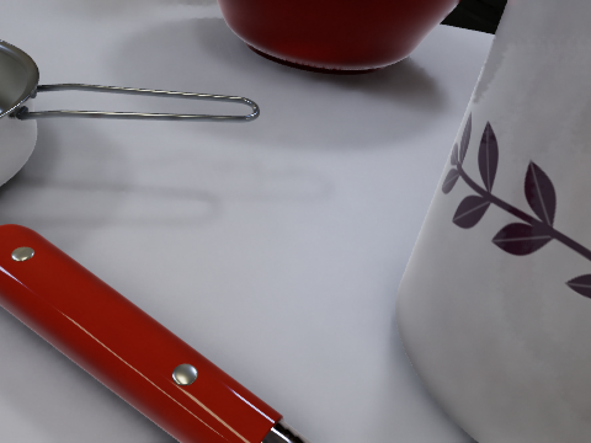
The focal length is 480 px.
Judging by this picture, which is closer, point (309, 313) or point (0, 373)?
point (0, 373)

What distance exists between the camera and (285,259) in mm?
142

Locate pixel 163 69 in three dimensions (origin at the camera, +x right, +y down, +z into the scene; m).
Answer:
(-0.066, -0.076, 0.240)

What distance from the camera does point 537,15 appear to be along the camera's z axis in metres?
0.075

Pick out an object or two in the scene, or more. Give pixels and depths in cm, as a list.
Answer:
- utensil [154,382]: 9.1 cm

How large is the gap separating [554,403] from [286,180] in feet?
0.367

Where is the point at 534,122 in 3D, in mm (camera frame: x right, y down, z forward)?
(37, -15, 76)

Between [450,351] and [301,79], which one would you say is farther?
[301,79]

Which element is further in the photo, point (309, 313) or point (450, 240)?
point (309, 313)

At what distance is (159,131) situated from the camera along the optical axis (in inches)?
7.52

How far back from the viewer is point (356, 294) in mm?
134

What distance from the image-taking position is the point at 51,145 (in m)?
0.172

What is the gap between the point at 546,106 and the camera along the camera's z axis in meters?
0.074

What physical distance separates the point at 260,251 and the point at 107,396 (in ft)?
0.192

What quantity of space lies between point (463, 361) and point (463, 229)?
0.027m

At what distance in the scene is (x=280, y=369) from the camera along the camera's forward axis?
0.111m

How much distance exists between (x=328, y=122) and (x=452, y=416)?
14.4 cm

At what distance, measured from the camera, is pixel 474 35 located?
0.379 m
